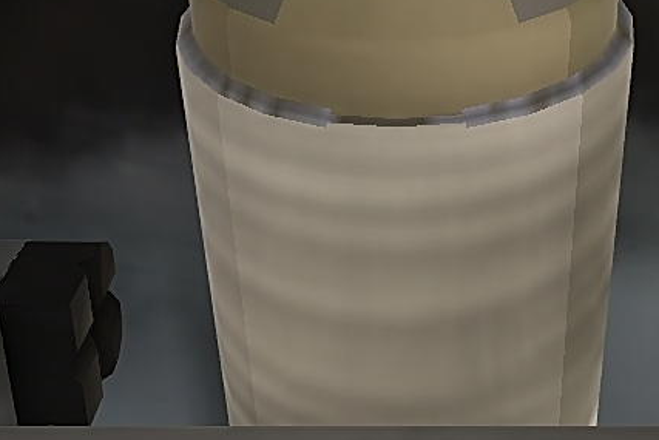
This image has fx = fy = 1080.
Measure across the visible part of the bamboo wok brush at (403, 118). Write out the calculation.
Real size ≈ 4.5 cm
Edge pixels: (185, 118), (626, 118)
Size in the image = 626 - 185 = 441 px
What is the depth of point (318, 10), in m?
0.098
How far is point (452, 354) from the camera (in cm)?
11.2
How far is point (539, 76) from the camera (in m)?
0.102
